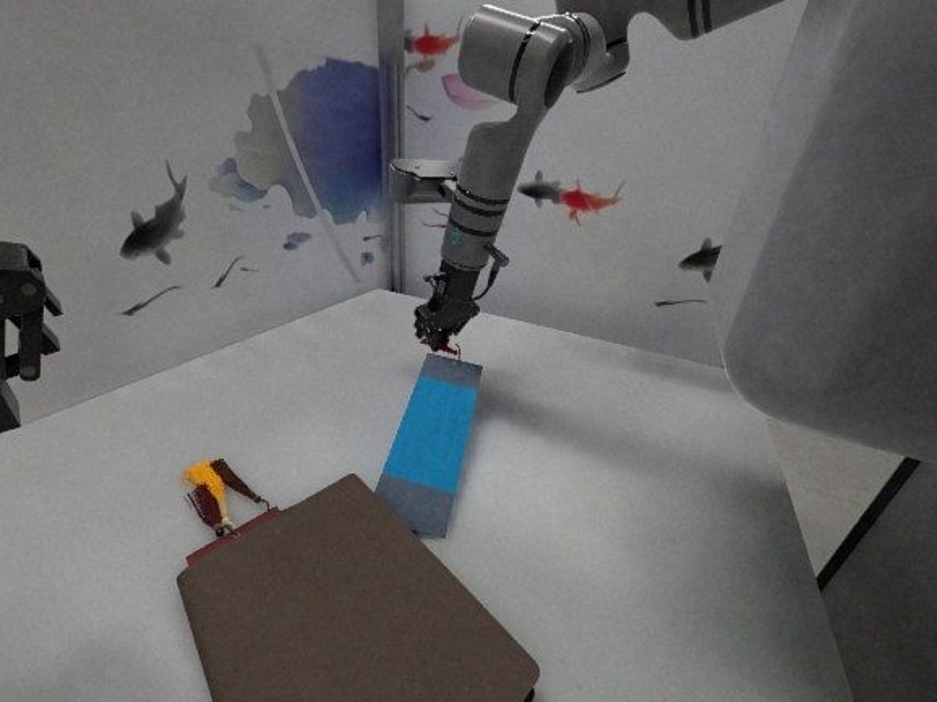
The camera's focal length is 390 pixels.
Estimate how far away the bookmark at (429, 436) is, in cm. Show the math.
Real size: about 7.1 cm
Endpoints: (397, 429), (465, 444)
Size in pixels = sqrt((465 - 397)^2 + (444 - 429)^2) = 70 px
Distance = focal length * real size / size in pixels = 390 * 7.1 / 70 = 39.6 cm
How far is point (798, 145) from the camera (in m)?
0.174
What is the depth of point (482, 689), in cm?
21.6
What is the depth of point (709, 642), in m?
0.262
